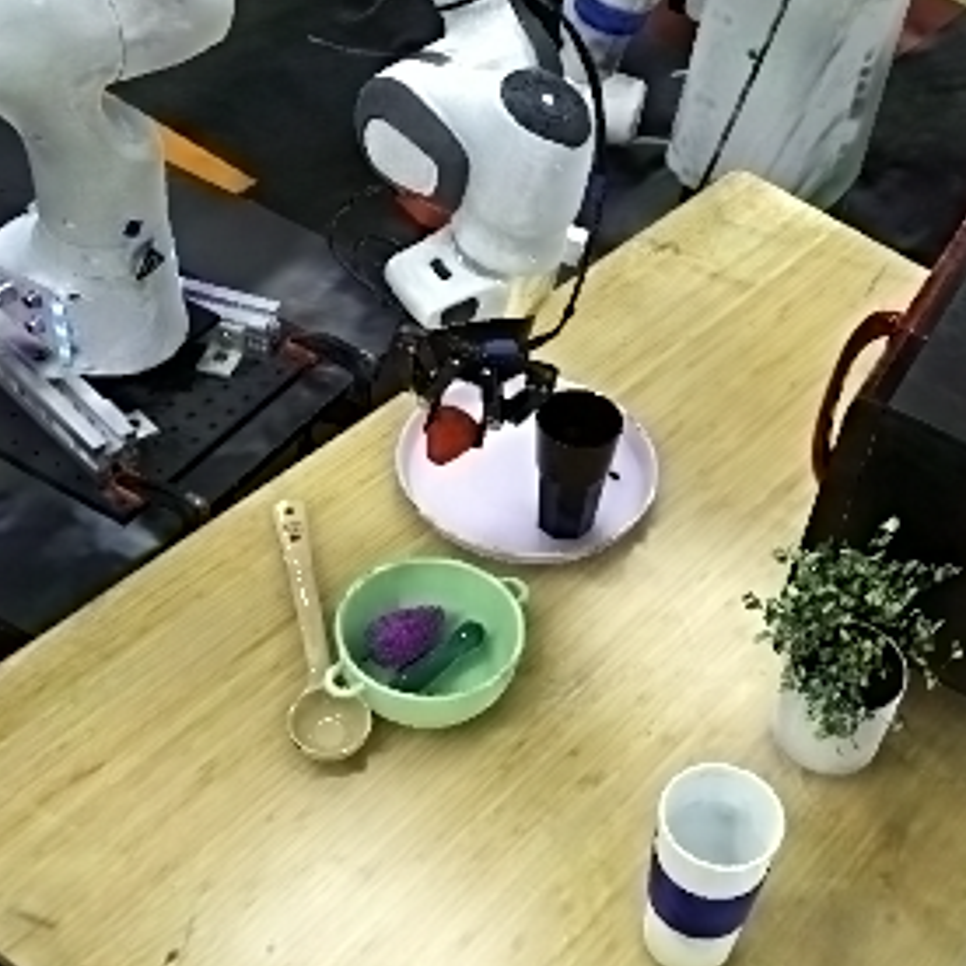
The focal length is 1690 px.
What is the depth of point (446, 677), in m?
1.42
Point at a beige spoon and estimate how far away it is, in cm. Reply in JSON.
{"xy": [327, 719], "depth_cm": 137.1}
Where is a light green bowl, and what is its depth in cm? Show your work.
Position in the image: (442, 589)
Edge pixels: (336, 623), (517, 660)
Span in pixels = √((517 − 336)² + (660 − 623)²) = 185 px
Actual span ≈ 15.1 cm
Depth = focal length × actual span ÷ span in pixels = 1690 × 15.1 ÷ 185 = 137.9 cm
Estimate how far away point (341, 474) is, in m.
1.57
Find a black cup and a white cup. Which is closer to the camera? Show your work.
Black cup: pixel (565, 481), depth ≈ 149.1 cm
White cup: pixel (719, 880), depth ≈ 115.8 cm
Comparison: 115.8 < 149.1
Answer: white cup
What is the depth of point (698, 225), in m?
1.95
